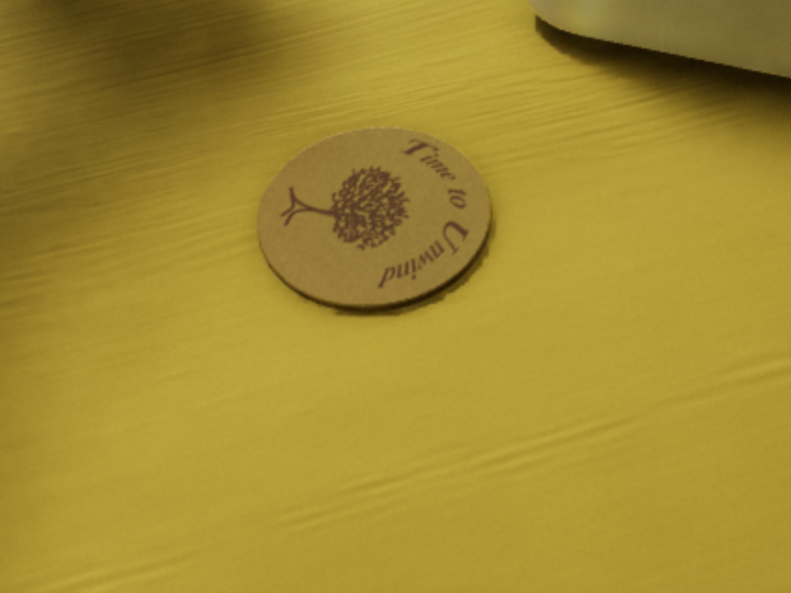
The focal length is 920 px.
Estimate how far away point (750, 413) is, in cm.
32.7
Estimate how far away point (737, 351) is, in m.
0.342
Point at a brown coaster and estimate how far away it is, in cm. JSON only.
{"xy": [353, 204], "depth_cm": 38.3}
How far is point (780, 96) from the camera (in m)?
0.420
